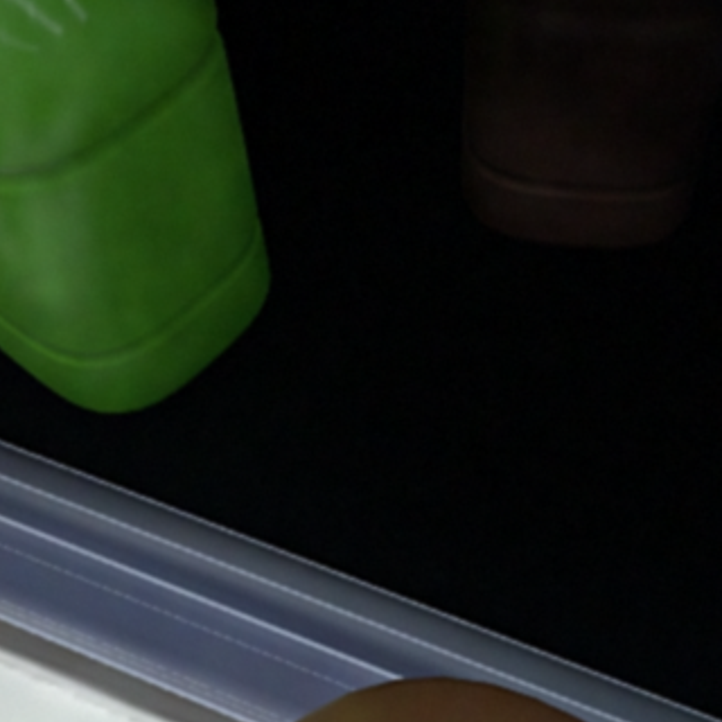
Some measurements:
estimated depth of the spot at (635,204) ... 0.416 m
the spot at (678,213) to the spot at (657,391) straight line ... 0.067 m
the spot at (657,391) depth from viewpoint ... 0.413 m
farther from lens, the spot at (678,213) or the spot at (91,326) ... the spot at (678,213)
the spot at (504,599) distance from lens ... 0.373 m
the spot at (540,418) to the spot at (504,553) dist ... 0.053 m
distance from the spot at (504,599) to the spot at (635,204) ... 0.146 m
